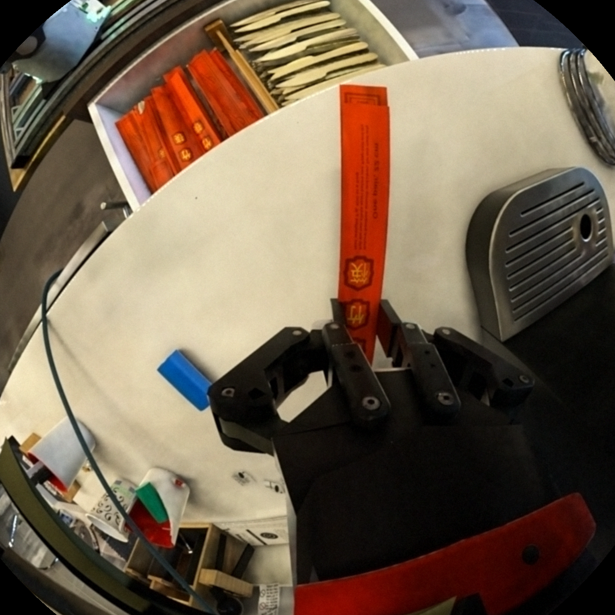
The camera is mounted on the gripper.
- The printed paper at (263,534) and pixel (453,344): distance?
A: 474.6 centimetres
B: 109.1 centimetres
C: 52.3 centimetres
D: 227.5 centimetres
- C: 52.3 centimetres
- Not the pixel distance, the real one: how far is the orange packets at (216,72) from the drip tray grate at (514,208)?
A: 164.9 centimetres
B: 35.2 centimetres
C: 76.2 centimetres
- B: 35.2 centimetres
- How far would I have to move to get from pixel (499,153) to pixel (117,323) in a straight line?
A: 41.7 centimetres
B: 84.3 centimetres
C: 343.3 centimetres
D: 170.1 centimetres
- A: 41.7 centimetres
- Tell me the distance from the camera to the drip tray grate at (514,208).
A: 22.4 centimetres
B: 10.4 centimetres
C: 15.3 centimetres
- C: 15.3 centimetres
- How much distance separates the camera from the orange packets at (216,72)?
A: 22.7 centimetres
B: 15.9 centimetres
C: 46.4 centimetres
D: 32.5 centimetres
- A: 22.7 centimetres
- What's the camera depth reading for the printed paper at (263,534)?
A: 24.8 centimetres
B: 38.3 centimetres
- B: 38.3 centimetres
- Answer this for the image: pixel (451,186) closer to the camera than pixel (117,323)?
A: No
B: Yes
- B: Yes
